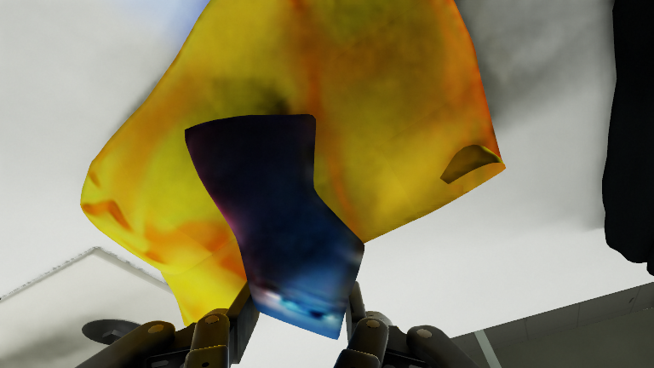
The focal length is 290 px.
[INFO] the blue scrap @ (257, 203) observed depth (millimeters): 107
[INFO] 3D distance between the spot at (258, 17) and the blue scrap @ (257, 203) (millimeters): 72
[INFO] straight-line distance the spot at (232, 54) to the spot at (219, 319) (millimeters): 105
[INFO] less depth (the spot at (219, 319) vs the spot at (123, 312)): spot at (219, 319)
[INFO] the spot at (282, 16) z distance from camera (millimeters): 113
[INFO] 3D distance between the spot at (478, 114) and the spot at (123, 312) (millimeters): 316
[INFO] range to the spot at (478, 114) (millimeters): 137
